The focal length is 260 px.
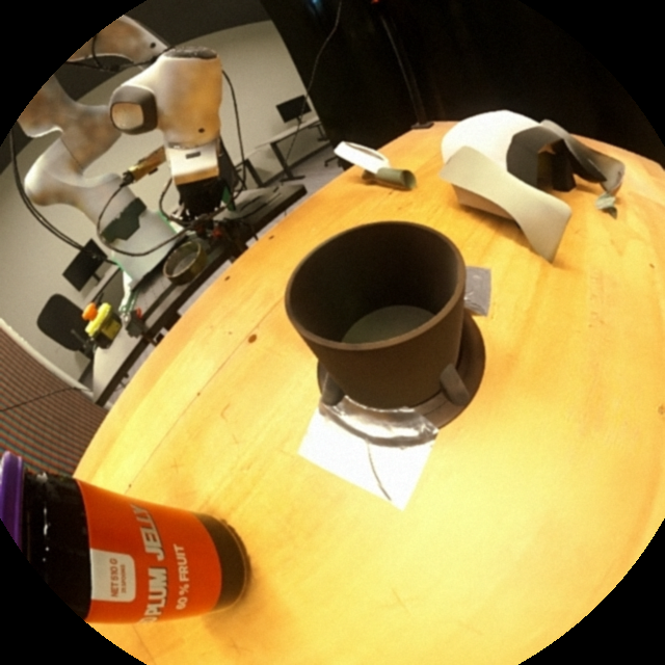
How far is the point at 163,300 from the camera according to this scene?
40.8 centimetres

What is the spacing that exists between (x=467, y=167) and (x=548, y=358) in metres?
0.166

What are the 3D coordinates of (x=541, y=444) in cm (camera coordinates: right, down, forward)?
(10.3, 5.5, 9.2)

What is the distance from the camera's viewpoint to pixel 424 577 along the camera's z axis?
78 millimetres

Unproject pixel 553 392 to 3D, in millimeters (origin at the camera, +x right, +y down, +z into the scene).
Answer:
(118, 32, 103)

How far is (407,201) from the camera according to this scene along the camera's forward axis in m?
0.262

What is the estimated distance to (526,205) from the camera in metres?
0.138

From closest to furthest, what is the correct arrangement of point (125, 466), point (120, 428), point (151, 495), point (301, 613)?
point (301, 613) < point (151, 495) < point (125, 466) < point (120, 428)

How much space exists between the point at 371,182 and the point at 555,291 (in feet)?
0.941

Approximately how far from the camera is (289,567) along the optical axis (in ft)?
0.326

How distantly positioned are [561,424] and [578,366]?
0.123 feet

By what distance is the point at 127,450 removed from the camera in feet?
0.647

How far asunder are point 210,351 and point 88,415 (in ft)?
4.176

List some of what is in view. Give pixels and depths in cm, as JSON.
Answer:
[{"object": "wide hollow ring", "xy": [198, 262], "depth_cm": 39.2}, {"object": "white curved shell", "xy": [476, 157], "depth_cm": 15.7}, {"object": "black round holder", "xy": [375, 299], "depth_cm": 17.1}, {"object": "stop button", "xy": [98, 326], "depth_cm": 39.5}]

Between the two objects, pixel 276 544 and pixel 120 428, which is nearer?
pixel 276 544

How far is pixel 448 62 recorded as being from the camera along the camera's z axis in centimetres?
34.1

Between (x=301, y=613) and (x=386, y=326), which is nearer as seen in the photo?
(x=301, y=613)

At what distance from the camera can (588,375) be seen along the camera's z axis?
96 mm
